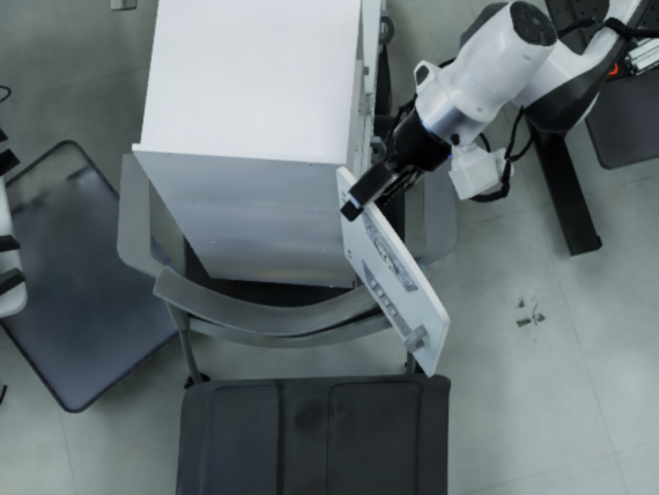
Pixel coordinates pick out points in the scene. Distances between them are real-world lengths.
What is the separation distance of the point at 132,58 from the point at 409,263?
1.675 metres

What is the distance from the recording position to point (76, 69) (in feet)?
9.801

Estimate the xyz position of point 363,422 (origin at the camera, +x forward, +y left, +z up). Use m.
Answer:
(2.468, -0.071, -0.362)

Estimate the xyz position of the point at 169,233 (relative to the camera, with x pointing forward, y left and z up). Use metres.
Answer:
(2.876, 0.385, 0.035)

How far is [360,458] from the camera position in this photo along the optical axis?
96.26 inches

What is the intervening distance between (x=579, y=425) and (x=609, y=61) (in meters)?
1.422

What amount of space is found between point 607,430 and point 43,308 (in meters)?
1.314

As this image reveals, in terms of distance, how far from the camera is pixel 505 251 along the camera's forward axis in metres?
2.843

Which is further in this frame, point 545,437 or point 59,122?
point 59,122

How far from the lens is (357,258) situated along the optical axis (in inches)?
75.16

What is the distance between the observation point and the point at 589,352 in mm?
2777

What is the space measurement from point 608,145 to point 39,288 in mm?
1323

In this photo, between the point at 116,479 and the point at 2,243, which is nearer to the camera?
the point at 2,243

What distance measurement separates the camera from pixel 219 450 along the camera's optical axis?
2452 mm

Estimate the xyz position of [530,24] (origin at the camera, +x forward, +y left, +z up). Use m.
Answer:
(1.380, -0.232, 0.258)

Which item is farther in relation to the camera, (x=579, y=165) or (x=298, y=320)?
(x=579, y=165)

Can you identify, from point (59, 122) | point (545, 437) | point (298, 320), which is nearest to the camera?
point (298, 320)

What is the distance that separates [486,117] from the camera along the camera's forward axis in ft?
4.714

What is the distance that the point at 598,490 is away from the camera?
8.852 ft

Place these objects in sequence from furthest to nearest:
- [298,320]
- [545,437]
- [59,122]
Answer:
[59,122]
[545,437]
[298,320]

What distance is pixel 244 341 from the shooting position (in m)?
2.347

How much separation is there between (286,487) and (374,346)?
0.488 metres

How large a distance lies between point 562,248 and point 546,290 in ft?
0.370
